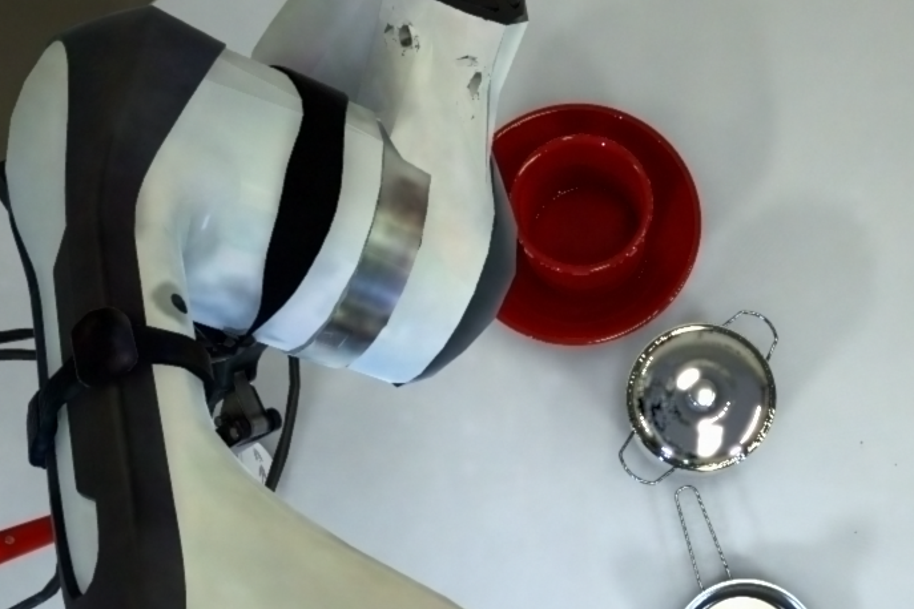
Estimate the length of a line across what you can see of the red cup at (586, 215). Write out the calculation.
True size: about 10.8 cm
Opposite edges: (549, 141), (621, 284)
Size in pixels = sqrt((621 - 549)^2 + (284 - 141)^2) = 160 px
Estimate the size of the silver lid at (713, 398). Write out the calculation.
True size: about 9.5 cm
Opposite edges: (626, 398), (776, 398)
Size in pixels = 776 - 626 = 150 px
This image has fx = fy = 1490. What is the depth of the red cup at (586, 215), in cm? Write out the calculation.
Distance = focal length * true size / size in pixels = 1490 * 10.8 / 160 = 100.6 cm
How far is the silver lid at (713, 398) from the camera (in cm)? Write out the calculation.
Distance = focal length * true size / size in pixels = 1490 * 9.5 / 150 = 94.4 cm
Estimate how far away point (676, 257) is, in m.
0.990
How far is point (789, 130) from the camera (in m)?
1.037
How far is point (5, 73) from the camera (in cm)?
183.0
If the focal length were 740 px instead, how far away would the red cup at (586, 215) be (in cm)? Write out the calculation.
Distance = focal length * true size / size in pixels = 740 * 10.8 / 160 = 50.0 cm
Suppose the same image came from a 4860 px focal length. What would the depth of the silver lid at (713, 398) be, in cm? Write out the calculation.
Distance = focal length * true size / size in pixels = 4860 * 9.5 / 150 = 307.8 cm
